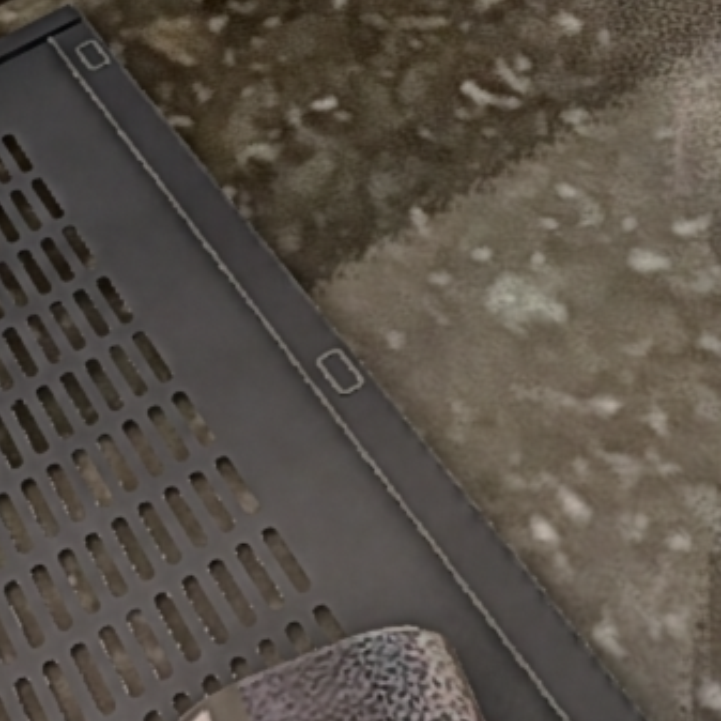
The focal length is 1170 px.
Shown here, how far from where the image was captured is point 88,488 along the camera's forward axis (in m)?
0.281

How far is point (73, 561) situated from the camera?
0.271 metres

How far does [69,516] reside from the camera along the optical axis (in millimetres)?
277

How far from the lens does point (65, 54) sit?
1.254 feet

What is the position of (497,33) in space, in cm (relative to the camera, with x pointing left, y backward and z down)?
(-4.1, -35.8, -9.7)

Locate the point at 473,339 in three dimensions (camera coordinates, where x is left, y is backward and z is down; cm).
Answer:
(-2.8, -29.1, -0.5)

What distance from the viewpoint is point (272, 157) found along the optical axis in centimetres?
34.3

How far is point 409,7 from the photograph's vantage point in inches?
14.67

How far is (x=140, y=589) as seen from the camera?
26.2 centimetres

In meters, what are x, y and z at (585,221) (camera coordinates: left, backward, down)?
(-0.059, -0.308, -0.036)

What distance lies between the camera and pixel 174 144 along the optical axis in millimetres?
348

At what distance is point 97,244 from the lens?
331 millimetres
